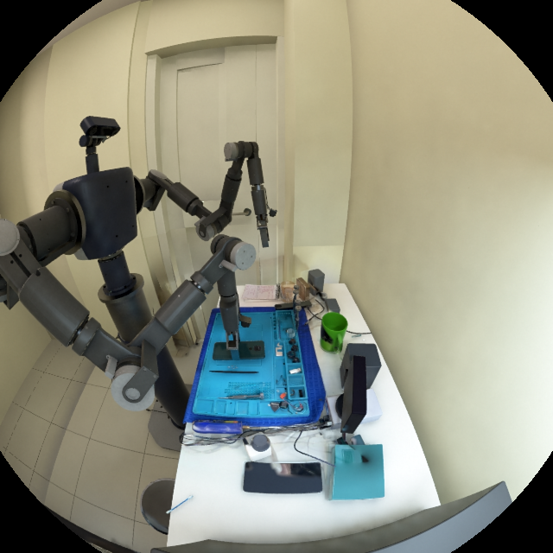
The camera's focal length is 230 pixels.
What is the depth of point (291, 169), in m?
0.92
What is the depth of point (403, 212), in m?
0.56
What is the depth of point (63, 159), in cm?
83.5
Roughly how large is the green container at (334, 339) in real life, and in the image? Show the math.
Actual span ≈ 13.0 cm
Opposite edges: (328, 351), (336, 312)
Apparent span = √((336 − 328)² + (351 − 312)²) = 40 px
